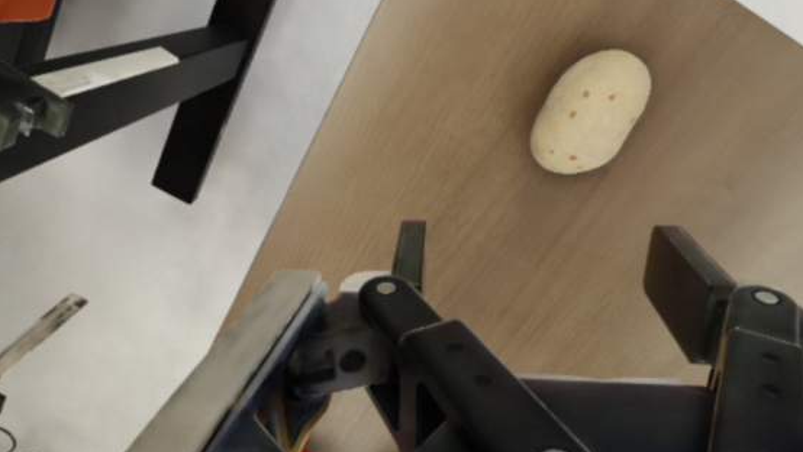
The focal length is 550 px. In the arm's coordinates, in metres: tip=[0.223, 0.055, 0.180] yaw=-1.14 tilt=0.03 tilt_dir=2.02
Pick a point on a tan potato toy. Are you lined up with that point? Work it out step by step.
Tan potato toy: at (560, 134)
Spot straight below the gripper: (504, 136)
Offset right in the image ~ 0.022 m
Offset up in the image ~ 0.011 m
Image right, in the arm's axes = (cos(yaw), sin(yaw)) = (cos(-1.14), sin(-1.14)) = (0.418, -0.909)
Image up, in the arm's axes = (-sin(yaw), cos(yaw)) = (0.909, 0.418)
Move = offset right * image right + offset up * image up = 0.022 * (0.418, -0.909) + 0.011 * (0.909, 0.418) = (0.019, -0.015) m
New position = tip + move = (0.223, 0.055) + (0.019, -0.015) = (0.242, 0.040) m
Length of the move = sqrt(0.019**2 + (-0.015)**2) = 0.024 m
Lined up (within 0.02 m)? 0.024 >= 0.02, so no
